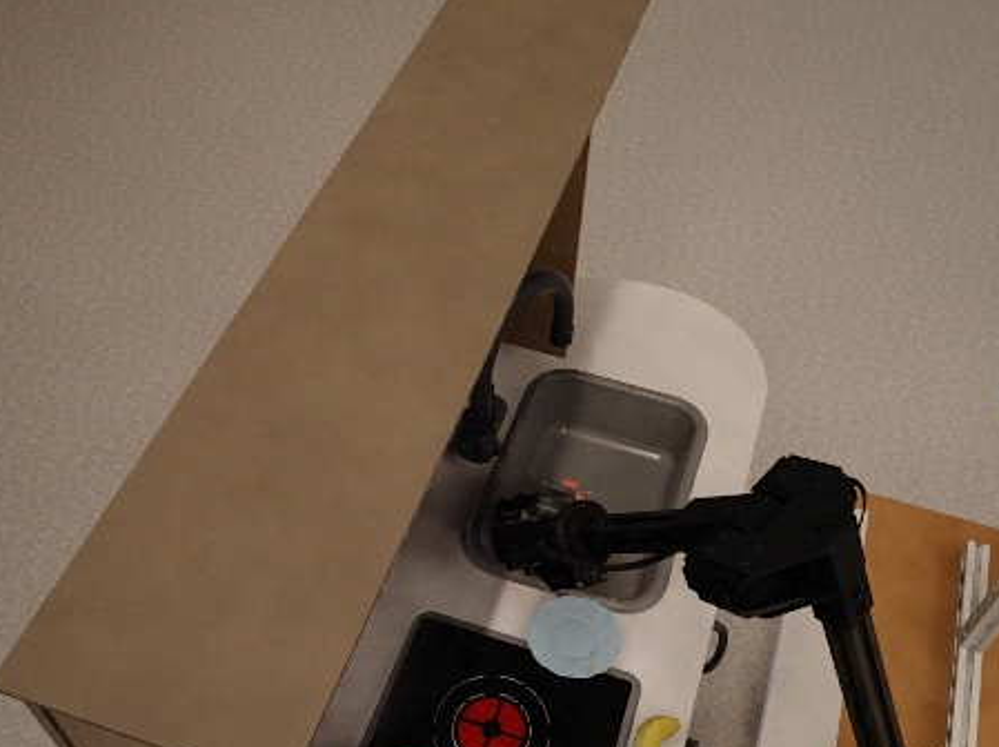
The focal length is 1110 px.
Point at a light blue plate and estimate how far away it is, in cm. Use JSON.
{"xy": [575, 634], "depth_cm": 91.5}
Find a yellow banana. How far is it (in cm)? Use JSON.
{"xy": [653, 730], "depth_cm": 85.0}
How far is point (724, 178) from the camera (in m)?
2.15
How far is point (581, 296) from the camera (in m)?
1.16
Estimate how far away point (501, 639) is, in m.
0.91
